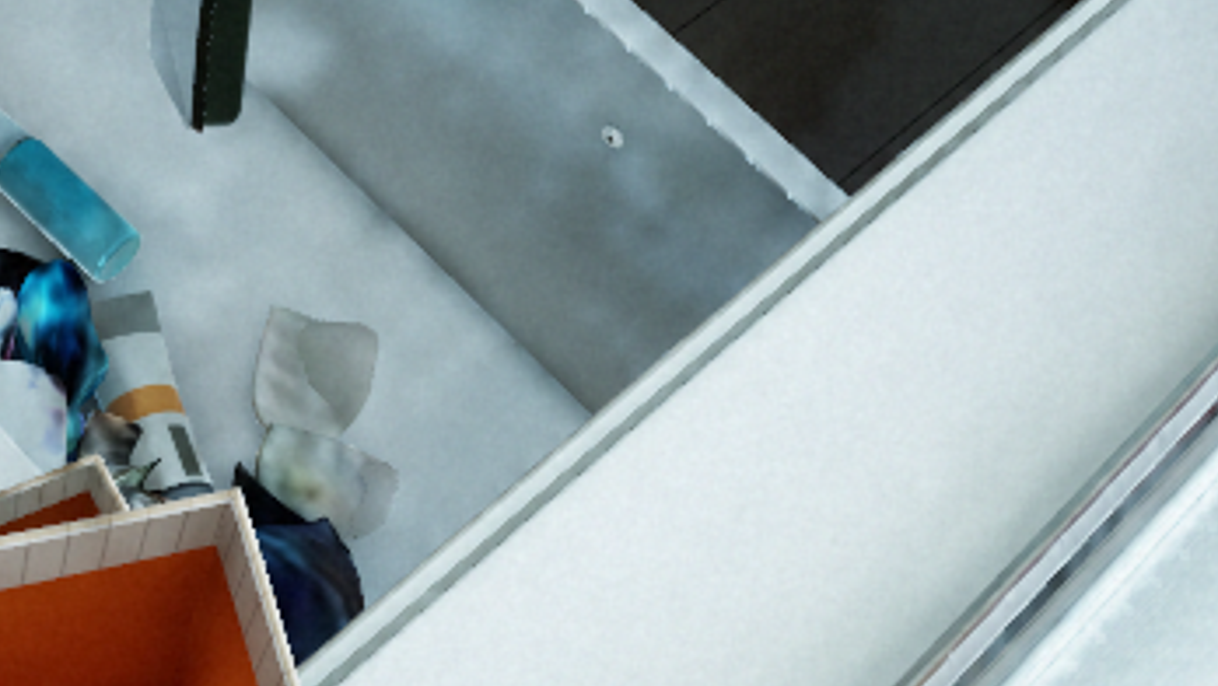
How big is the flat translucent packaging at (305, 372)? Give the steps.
Actual size ~ 5.0 cm
Edges: (255, 363), (370, 385)
Apparent size = sqrt((370 - 255)**2 + (385 - 363)**2) = 117 px
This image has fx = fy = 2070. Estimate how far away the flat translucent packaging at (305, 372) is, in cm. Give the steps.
Depth = focal length * actual size / apparent size = 2070 * 5.0 / 117 = 88.5 cm
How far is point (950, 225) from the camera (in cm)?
45.6
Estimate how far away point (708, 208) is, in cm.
74.7
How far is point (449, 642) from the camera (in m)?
0.38
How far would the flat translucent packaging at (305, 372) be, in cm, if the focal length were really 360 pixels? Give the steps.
Depth = focal length * actual size / apparent size = 360 * 5.0 / 117 = 15.4 cm
